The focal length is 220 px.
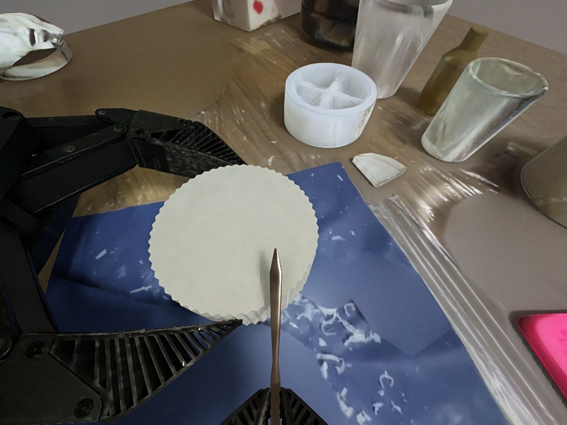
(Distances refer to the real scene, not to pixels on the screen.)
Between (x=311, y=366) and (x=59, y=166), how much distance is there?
0.176 m

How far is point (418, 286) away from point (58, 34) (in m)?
0.534

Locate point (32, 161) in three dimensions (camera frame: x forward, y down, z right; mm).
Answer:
(101, -24, -118)

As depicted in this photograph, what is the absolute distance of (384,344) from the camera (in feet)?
0.449

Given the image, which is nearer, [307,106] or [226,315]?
[226,315]

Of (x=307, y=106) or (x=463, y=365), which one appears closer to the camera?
(x=463, y=365)

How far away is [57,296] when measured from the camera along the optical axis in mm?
149

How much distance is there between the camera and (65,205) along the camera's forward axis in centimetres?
12.5

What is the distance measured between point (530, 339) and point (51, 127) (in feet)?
1.030

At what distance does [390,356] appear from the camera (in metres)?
0.134

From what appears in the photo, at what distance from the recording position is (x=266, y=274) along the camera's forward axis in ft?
0.324

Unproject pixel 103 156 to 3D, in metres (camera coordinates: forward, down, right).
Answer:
(0.123, -0.031, -0.103)

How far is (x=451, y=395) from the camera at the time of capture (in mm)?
124

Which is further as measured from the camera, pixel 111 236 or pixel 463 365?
pixel 111 236

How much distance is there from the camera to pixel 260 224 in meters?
0.112

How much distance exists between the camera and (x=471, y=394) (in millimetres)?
125
